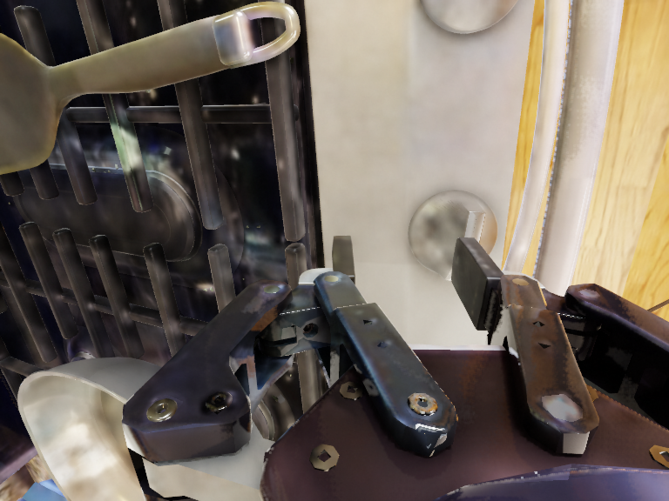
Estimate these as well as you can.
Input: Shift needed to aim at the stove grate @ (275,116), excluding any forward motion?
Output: To aim the arm at the stove grate @ (275,116), jog it 5.8 cm to the left and 5.2 cm up.
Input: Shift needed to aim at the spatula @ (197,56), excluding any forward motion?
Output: To aim the arm at the spatula @ (197,56), jog it 9.5 cm to the left and 8.0 cm up.
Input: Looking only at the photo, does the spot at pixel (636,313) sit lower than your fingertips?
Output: Yes.
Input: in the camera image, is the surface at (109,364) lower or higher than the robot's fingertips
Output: In the camera image, the surface at (109,364) appears lower than the robot's fingertips.
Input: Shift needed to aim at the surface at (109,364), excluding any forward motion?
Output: To aim the arm at the surface at (109,364), jog it 20.2 cm to the left and 13.3 cm down.
